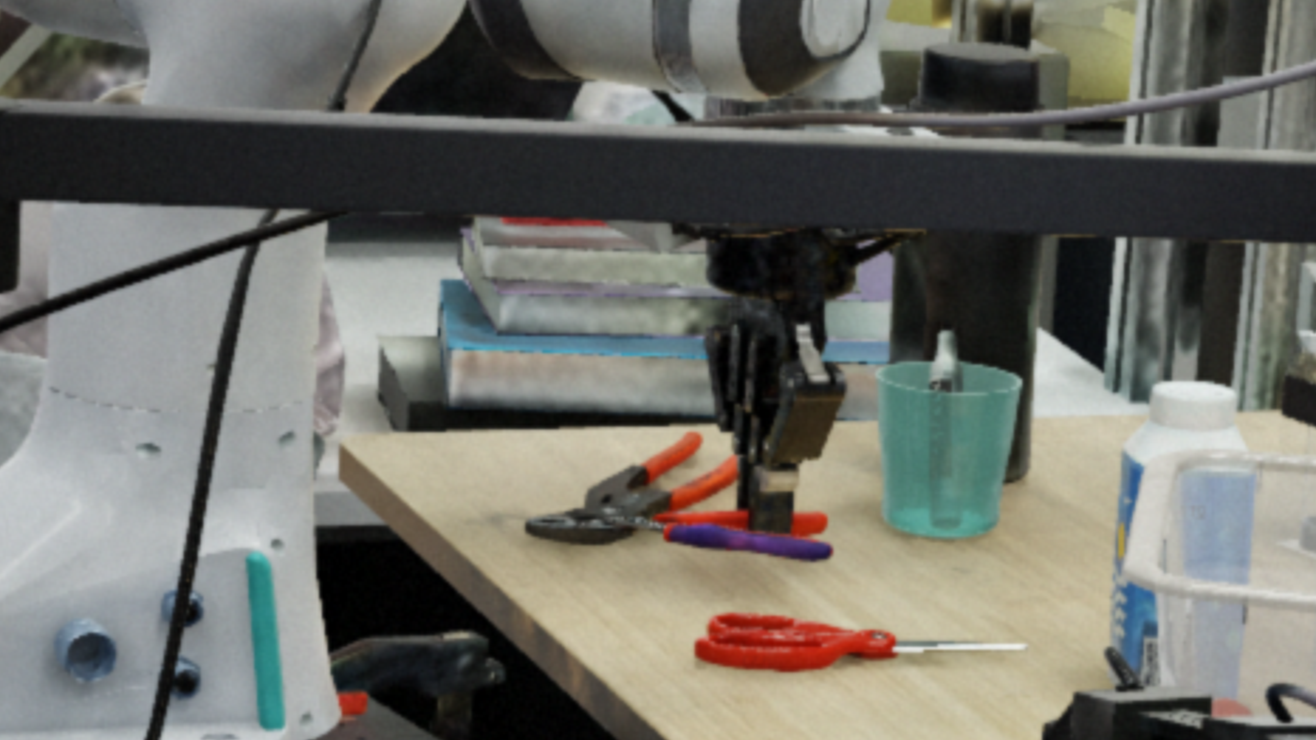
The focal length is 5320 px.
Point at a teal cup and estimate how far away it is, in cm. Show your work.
Location: (953, 467)
Edge pixels: (948, 392), (948, 538)
Apparent span = 538 - 392 = 146 px
True span ~ 8.0 cm
Distance from the camera = focal length * true span / apparent span = 5320 * 8.0 / 146 = 291.5 cm
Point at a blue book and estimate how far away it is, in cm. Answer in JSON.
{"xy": [639, 391], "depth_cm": 307.7}
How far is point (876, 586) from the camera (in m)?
2.68
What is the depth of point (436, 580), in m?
4.42
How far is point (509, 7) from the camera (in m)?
2.53
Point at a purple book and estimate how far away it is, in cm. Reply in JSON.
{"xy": [543, 317], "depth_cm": 309.6}
